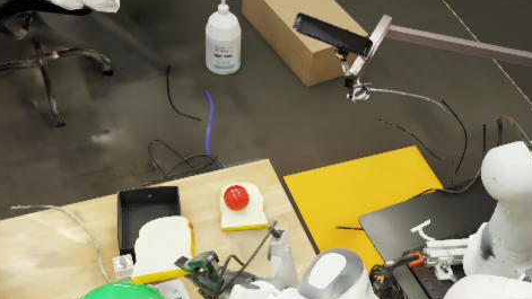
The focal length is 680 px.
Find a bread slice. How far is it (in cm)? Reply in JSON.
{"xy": [163, 239], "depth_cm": 121.3}
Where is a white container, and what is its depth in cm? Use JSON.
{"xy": [226, 55], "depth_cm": 292.2}
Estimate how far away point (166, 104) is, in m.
2.834
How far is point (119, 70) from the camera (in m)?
2.929
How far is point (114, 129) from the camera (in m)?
2.706
